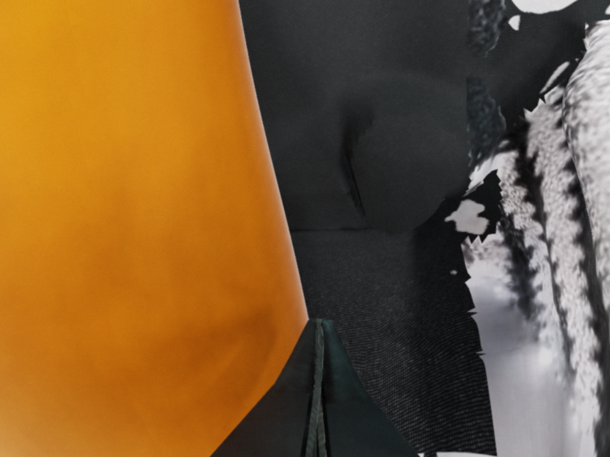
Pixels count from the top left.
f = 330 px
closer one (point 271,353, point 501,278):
point 271,353
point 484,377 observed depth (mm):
277
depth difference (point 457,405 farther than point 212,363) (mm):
154
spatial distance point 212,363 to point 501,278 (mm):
319
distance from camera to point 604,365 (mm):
175
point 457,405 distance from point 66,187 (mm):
297
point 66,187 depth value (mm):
88
